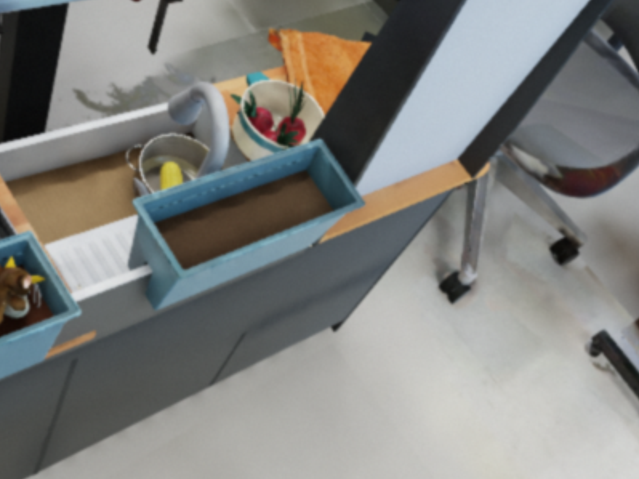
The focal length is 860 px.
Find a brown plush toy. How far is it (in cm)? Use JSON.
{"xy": [10, 287], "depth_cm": 79.8}
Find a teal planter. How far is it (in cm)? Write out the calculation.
Position in the image: (271, 221)
Edges: (128, 262), (344, 172)
Apparent span = sqrt((344 - 128)^2 + (262 - 172)^2) = 234 px
Actual span: about 27.5 cm
Distance = focal length * actual span / apparent span = 860 * 27.5 / 234 = 101.1 cm
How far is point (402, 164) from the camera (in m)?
1.253
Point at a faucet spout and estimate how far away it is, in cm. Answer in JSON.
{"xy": [194, 100], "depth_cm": 99.2}
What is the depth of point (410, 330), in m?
1.916
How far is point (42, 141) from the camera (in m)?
1.111
